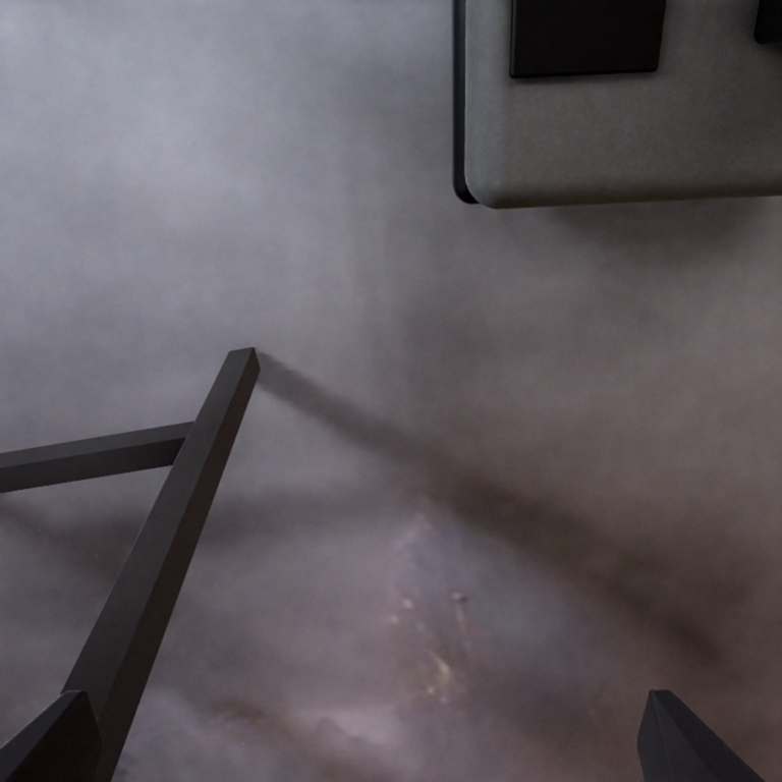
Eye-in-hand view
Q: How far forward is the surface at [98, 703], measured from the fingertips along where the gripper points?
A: Approx. 22.9 centimeters.
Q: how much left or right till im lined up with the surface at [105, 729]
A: 18.7 centimeters left.
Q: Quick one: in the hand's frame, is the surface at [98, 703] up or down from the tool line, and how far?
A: 30.3 centimeters down.
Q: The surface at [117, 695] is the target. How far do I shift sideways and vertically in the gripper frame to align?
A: 18.8 centimeters left and 31.1 centimeters down.
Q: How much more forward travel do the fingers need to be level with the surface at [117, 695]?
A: Approx. 24.1 centimeters.
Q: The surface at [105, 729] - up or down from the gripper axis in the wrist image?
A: Down.
